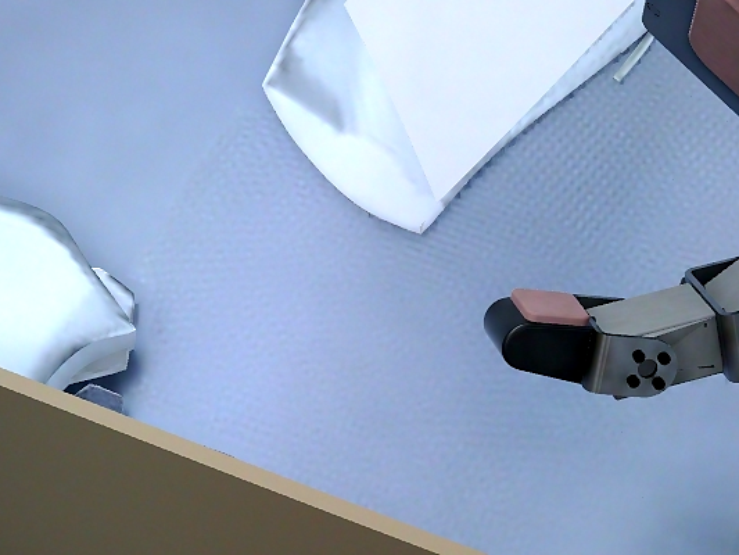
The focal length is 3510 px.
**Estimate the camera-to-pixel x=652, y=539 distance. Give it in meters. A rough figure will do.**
1.2

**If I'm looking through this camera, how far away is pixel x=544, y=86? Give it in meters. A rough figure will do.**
1.2

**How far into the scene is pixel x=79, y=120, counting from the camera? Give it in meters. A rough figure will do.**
1.2

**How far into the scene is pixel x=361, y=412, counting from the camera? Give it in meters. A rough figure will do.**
1.2

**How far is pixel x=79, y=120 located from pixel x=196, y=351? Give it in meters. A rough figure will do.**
0.1

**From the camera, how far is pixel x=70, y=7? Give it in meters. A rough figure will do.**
1.2

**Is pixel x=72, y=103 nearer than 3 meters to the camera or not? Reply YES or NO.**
YES

